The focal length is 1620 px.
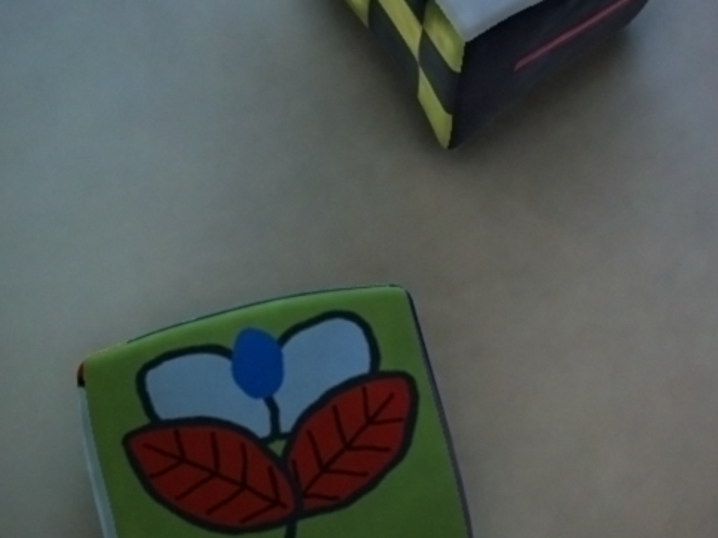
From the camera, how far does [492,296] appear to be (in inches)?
18.29

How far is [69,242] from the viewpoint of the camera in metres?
0.466

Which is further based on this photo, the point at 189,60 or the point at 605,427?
the point at 189,60

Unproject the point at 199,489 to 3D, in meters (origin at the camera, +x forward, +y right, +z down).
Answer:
(0.364, -0.036, 0.049)

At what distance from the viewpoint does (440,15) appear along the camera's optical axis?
1.330ft

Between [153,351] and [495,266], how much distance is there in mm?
129

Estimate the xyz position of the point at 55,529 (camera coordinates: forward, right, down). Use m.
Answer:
(0.441, -0.082, 0.071)

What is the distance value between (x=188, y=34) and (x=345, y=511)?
181 mm

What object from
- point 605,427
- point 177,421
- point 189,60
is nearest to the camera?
point 177,421

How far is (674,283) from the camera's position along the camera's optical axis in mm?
467

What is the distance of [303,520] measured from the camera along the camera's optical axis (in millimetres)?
363

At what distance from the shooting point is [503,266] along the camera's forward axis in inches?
18.40

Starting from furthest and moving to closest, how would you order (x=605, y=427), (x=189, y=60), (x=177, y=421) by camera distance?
(x=189, y=60)
(x=605, y=427)
(x=177, y=421)

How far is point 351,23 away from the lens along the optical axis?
19.25 inches

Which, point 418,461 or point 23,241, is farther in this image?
point 23,241

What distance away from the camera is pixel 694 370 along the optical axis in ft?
1.509

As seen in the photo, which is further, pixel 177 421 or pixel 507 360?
pixel 507 360

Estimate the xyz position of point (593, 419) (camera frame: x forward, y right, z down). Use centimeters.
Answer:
(45.5, 6.6, 4.2)

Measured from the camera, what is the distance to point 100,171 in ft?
1.550

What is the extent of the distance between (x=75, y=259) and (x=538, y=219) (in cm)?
13.4

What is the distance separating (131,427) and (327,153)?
0.135m

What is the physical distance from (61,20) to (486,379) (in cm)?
16.6

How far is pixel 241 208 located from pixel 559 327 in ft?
0.321
